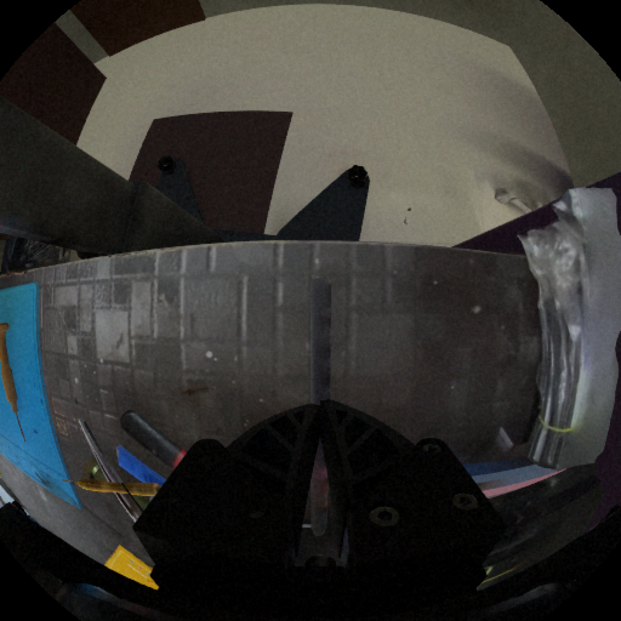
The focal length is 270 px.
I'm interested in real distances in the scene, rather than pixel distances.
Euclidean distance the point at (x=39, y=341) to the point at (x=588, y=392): 41 cm.
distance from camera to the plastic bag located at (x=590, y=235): 9 cm.
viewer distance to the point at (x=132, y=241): 29 cm.
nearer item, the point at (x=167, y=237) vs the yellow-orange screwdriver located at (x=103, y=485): The yellow-orange screwdriver located at (x=103, y=485).
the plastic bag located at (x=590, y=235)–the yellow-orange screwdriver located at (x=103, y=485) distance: 35 cm.
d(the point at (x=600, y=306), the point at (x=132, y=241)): 46 cm.
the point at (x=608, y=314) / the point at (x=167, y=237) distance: 51 cm.
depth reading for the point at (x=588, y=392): 9 cm.
